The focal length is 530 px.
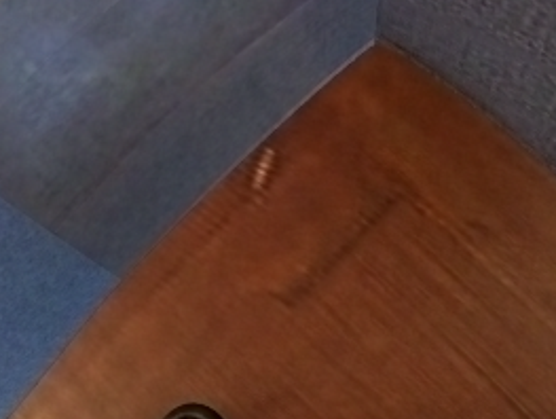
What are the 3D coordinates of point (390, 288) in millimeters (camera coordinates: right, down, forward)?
(51, 36, 239)

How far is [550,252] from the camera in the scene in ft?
0.774

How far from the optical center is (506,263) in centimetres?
23.7

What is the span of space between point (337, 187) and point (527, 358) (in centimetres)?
12.3

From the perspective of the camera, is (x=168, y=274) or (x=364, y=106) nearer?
(x=168, y=274)

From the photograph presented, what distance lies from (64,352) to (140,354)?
4.3cm

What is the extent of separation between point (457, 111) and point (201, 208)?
14.1 centimetres

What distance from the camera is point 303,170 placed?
10.41 inches

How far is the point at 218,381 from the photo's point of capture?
0.232m

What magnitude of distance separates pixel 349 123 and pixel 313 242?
0.217ft

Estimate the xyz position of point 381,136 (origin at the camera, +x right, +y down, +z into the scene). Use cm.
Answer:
(5.2, -3.8, 26.7)

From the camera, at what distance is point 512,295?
0.231 metres

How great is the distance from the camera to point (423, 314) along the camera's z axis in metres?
0.233

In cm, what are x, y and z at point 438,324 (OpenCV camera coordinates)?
(7.3, 5.1, 23.0)

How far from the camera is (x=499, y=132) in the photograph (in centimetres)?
26.1

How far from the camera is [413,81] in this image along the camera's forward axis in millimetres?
277

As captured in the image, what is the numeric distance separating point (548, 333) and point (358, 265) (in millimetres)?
97

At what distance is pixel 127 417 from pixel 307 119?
172mm

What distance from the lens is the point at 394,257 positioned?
0.244 m
